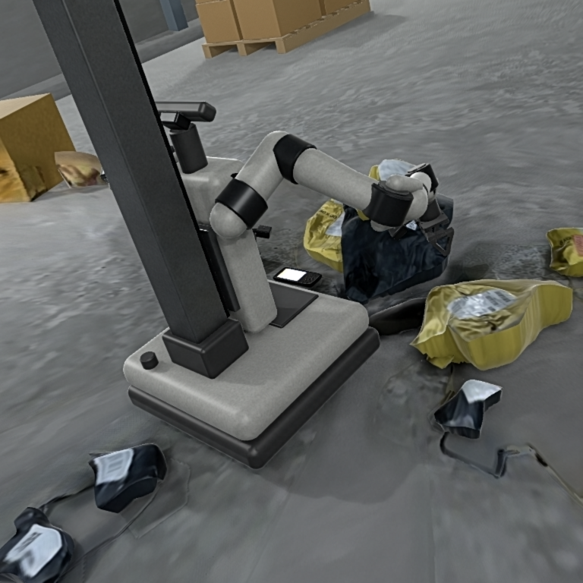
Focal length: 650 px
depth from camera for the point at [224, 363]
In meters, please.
Its depth is about 1.48 m.
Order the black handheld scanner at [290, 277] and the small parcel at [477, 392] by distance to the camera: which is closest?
Closer: the small parcel
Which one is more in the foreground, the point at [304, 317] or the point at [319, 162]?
The point at [319, 162], by the look of it.
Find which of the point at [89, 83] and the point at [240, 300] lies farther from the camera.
Looks like the point at [240, 300].
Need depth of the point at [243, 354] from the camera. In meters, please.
1.53 m or so.
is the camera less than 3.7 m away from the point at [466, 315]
yes
